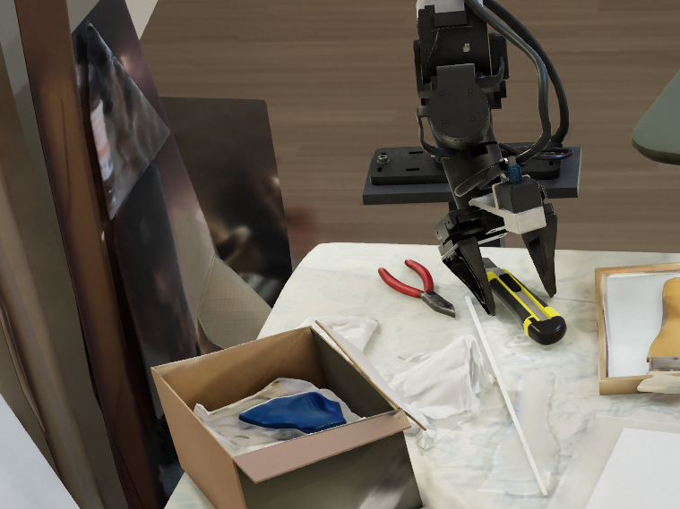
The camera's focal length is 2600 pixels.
Find the depth of the blue rag @ x=312, y=403. Use centimeters. around 224 centimeters
How far does the camera sit from the wooden framed white board @ x=618, y=383, in centimeters? around 233 centimeters
Report the depth value at the flat brush @ x=676, y=354. Use centimeters. around 236 centimeters
Find the real distance, not the image one, between pixel x=545, y=284 and the blue rag @ x=312, y=403. Use centimeters. around 36 centimeters
From where this photo was taken, how far away is pixel x=424, y=406, in centimeters? around 234 centimeters
Camera-to-pixel x=430, y=6 range, in centimeters? around 251 centimeters
how far away is pixel x=529, y=332 from the camera in this shot
Use centimeters. around 243 centimeters
Tell me the distance from the viewpoint to pixel x=467, y=172. Use centimeters. around 249 centimeters
